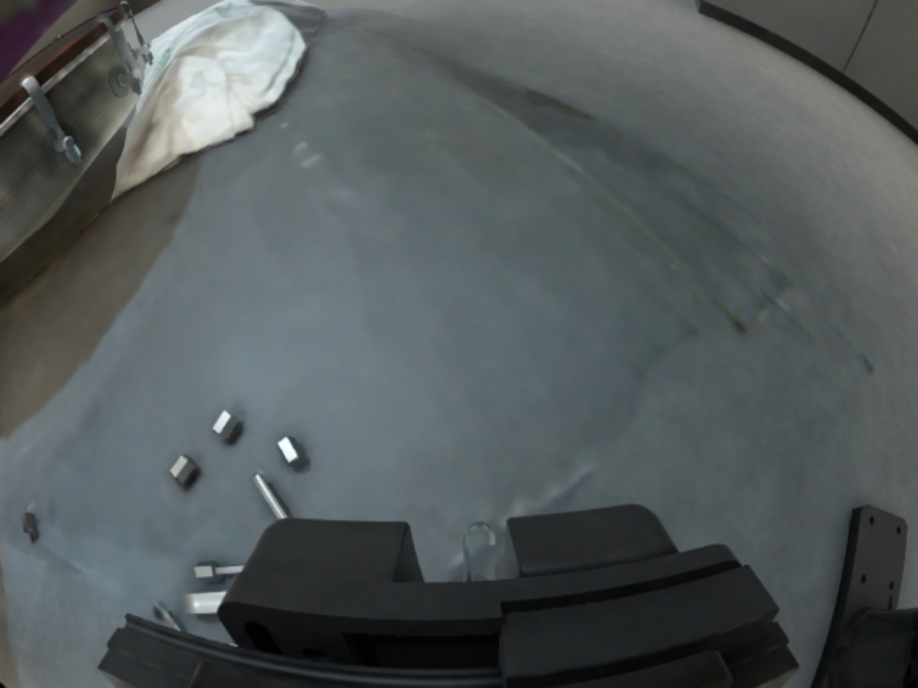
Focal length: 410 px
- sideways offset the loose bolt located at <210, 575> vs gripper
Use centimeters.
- From here, 12.9 cm to the left.
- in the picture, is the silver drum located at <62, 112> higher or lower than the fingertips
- In the picture, the silver drum located at <62, 112> appears higher than the fingertips.
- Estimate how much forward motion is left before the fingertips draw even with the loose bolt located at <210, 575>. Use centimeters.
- About 1.2 cm, forward only.
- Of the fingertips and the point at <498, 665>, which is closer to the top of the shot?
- The fingertips are nearer the top of the shot than the point at <498, 665>.
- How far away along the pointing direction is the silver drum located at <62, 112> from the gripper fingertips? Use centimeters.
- 12.4 cm more.
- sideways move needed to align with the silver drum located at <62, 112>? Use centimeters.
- Roughly 32.2 cm to the left for the silver drum located at <62, 112>.
